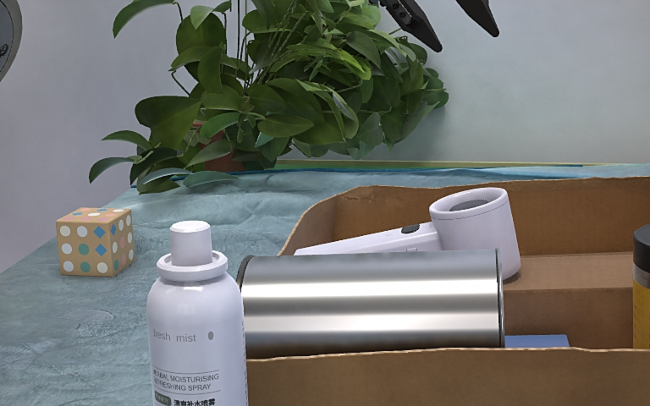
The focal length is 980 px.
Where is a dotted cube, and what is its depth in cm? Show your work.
Pixel: (79, 249)
Endpoints: (57, 245), (133, 239)
Span in pixels = √((133 - 57)² + (245 - 239)²) = 76 px
Actual span ≈ 7.7 cm
Distance = focal length · actual span / span in pixels = 980 · 7.7 / 76 = 99.3 cm
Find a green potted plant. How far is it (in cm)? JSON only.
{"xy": [323, 79], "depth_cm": 123.2}
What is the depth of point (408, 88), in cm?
138.1
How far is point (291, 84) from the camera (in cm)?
111.3
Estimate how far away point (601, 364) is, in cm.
51.6
